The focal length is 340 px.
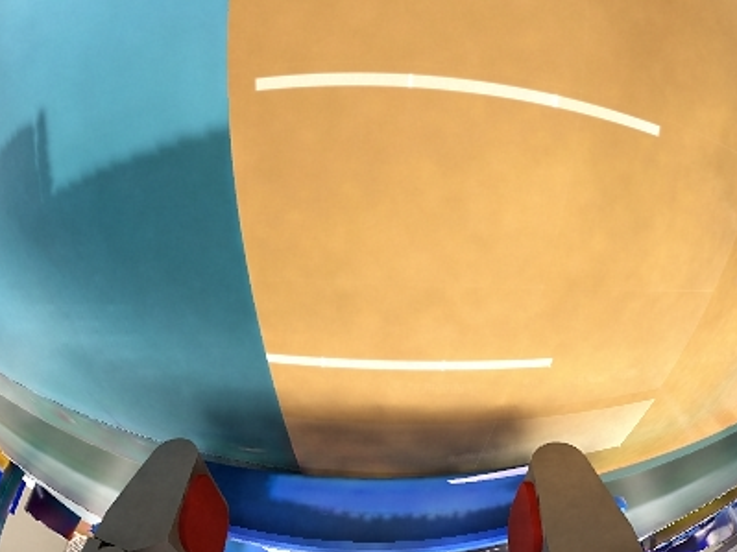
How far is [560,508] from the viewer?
2.55 inches

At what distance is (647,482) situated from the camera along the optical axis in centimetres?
16.6

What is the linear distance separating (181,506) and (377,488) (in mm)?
83

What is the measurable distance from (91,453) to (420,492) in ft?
0.841

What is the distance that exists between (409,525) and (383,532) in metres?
0.011

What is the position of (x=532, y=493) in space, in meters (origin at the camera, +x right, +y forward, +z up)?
(0.046, 0.073, -0.063)

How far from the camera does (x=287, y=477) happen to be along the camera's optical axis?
0.133 metres

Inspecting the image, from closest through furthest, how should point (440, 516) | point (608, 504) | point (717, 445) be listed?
1. point (608, 504)
2. point (440, 516)
3. point (717, 445)

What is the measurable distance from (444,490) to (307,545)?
0.062 m

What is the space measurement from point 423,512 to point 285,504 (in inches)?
2.31

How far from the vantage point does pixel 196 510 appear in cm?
7.7

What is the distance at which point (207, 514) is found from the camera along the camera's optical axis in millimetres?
83

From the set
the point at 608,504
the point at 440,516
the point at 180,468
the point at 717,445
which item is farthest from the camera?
the point at 717,445

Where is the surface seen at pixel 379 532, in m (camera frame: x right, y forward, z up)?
(0.002, 0.106, -0.101)

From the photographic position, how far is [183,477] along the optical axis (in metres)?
0.083

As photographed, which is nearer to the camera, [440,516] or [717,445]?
[440,516]

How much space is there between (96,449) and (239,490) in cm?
15.5

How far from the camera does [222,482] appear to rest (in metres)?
0.127

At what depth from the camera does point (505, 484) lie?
11.8 centimetres

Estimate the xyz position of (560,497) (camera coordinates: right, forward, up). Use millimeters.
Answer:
(52, 68, -62)

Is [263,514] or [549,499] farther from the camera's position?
[263,514]

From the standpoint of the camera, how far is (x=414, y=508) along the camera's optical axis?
0.114 meters

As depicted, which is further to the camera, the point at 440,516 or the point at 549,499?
the point at 440,516
